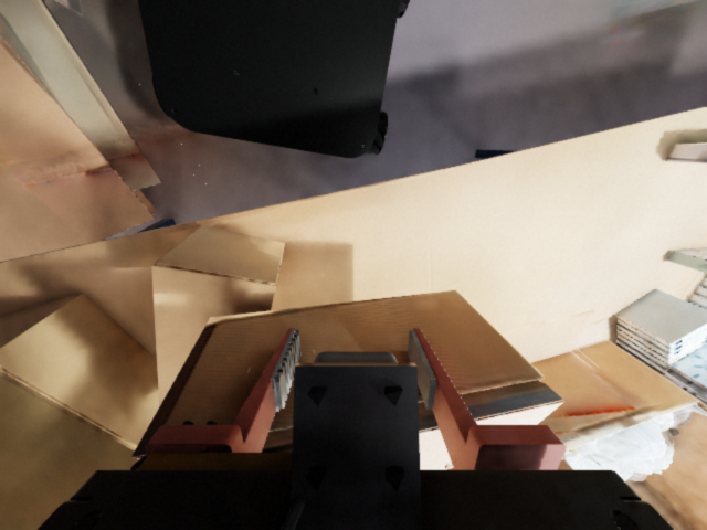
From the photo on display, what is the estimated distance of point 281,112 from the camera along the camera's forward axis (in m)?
0.592

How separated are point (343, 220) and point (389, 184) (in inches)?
2.72

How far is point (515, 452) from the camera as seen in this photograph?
0.226ft

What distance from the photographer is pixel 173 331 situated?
0.647ft

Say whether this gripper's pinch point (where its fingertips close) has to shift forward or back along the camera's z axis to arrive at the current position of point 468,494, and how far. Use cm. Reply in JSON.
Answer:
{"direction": "back", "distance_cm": 9.1}

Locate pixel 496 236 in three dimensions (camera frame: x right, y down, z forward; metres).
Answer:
(0.211, -0.042, 0.330)

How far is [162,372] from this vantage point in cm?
21.7

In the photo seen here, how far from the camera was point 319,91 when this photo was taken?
58.6cm

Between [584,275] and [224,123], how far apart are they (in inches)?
34.20

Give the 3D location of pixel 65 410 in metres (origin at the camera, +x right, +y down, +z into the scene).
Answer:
(-0.280, 0.141, 0.217)

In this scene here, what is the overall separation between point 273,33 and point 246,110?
176mm

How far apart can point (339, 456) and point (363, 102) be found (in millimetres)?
750

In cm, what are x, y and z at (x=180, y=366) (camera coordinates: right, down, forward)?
(-16.8, 9.8, 21.7)

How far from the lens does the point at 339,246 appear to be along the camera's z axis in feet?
0.957

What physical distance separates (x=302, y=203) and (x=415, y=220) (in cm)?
14.6

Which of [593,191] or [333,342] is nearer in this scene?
[333,342]

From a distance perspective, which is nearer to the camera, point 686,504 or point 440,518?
point 440,518

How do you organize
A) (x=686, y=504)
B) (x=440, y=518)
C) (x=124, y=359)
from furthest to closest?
1. (x=686, y=504)
2. (x=124, y=359)
3. (x=440, y=518)

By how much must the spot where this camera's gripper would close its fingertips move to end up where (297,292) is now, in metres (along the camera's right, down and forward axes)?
(-0.079, -0.012, 0.168)

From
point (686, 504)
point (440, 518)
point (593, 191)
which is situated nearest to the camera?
point (440, 518)

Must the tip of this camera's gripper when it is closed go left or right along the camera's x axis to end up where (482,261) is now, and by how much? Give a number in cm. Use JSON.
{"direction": "right", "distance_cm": 19.9}

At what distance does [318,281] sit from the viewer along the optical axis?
1.020ft

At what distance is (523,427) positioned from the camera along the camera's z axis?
2.86 inches

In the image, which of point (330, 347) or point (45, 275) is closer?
point (330, 347)

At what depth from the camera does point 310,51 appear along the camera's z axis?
1.793 feet

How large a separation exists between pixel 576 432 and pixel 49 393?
73.2 centimetres

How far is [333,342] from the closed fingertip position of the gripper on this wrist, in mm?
19
